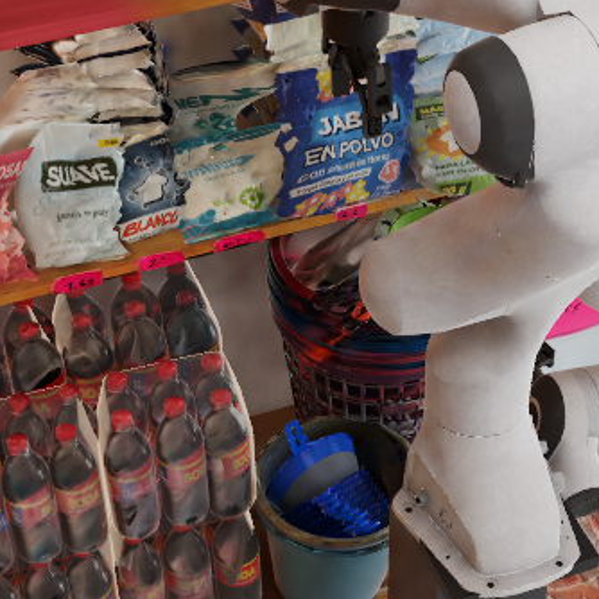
So how far away from us is the cola pack located at x=34, y=458 in this picture?
About 215cm from the camera.

I want to know how far point x=330, y=295 is from the camera.
Looks like 221cm.

Tell me the distance from the viewpoint to the teal detergent bag located at x=201, y=103.
It's about 216cm away.

Report the depth value at the wrapped cola bottle packs located at x=187, y=467.
223cm.

What distance separates point x=354, y=427 from the camera?
Its depth is about 245cm.

Need depth of point x=368, y=418 from the camera.
About 243cm from the camera.

Could you check which is nearer to the camera, point x=549, y=160 or point x=273, y=465?
point x=549, y=160

Find the distance between point x=113, y=76 and the camera.
It's 209cm away.

